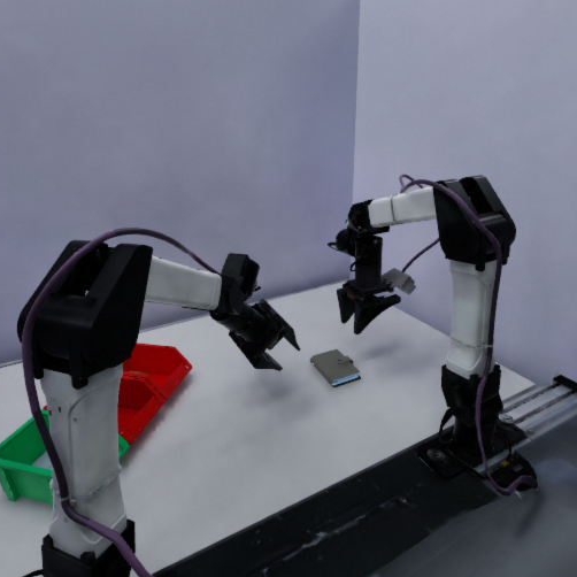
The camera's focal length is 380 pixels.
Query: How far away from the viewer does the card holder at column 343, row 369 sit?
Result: 88 centimetres
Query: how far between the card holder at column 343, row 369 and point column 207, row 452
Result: 34 centimetres
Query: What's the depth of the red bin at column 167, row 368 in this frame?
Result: 91 centimetres
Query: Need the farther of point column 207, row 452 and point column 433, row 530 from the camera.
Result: Point column 207, row 452
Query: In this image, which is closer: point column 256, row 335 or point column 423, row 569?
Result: Point column 423, row 569
